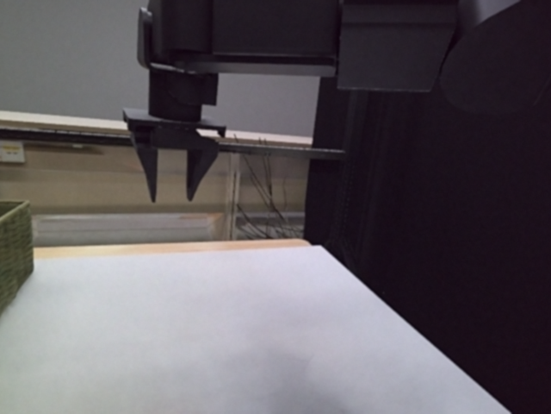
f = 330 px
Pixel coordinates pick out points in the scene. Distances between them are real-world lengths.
What distance is there between the spot at pixel (380, 32) and the spot at pixel (145, 268)? A rough figure will do. Say it as you would aloud. fifty-three centimetres
Straight-line distance, the spot at pixel (368, 326) to the spot at pixel (436, 229)? A rough figure will do. Say it as you would aloud. ninety-seven centimetres
which is deeper the spot at pixel (380, 32) or the spot at pixel (368, 326) the spot at pixel (368, 326)
Guess how far the spot at pixel (321, 293) is from the lens. A rough figure will do. Say it as you would aloud. fifty-six centimetres
Report the depth value at the spot at pixel (310, 216). A rough figure will do. Say it as you would aloud. one hundred sixty-four centimetres
checking depth order, the spot at pixel (145, 268) or the spot at pixel (436, 229) nearer the camera? the spot at pixel (145, 268)
